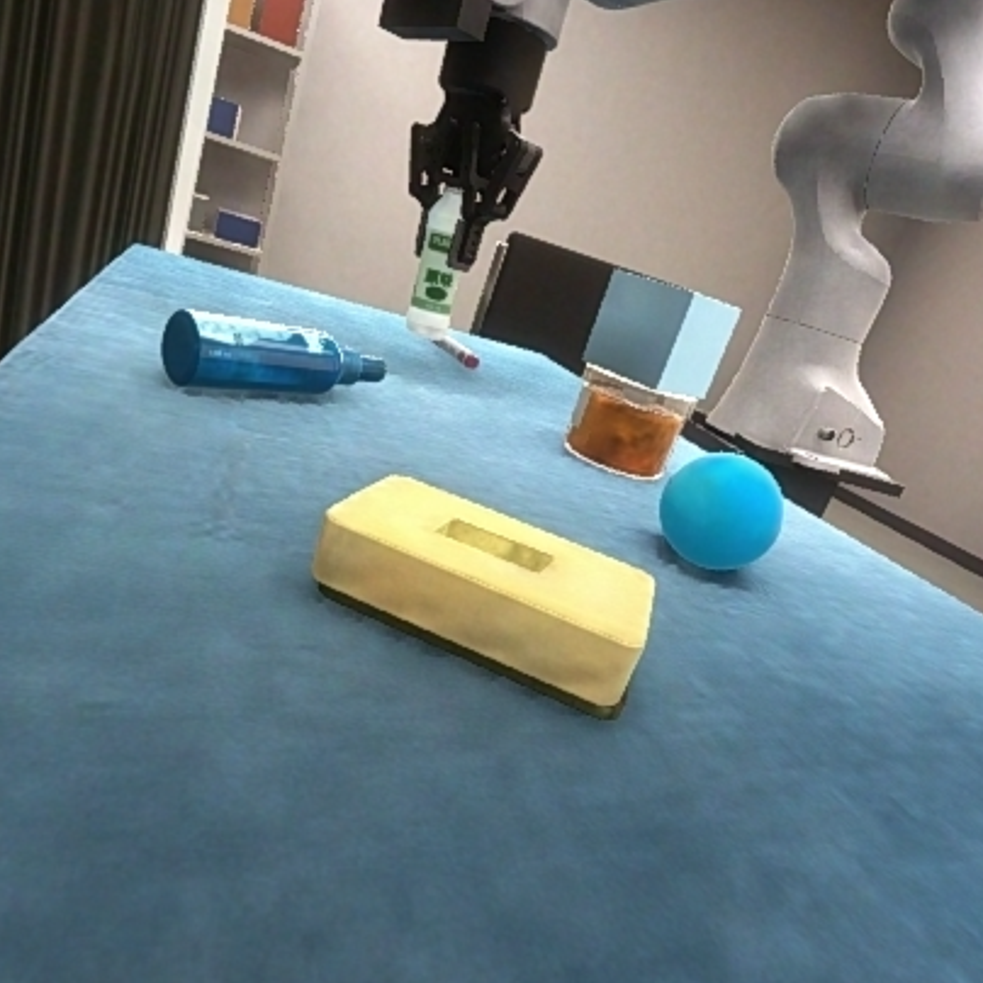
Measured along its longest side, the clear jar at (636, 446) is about 7.7 cm.
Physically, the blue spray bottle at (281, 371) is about 12.8 cm in length.
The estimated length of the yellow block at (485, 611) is 10.6 cm.
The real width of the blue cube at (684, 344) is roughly 9.5 cm.
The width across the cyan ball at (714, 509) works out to 6.0 cm.
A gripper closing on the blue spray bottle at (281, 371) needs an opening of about 4.1 cm.
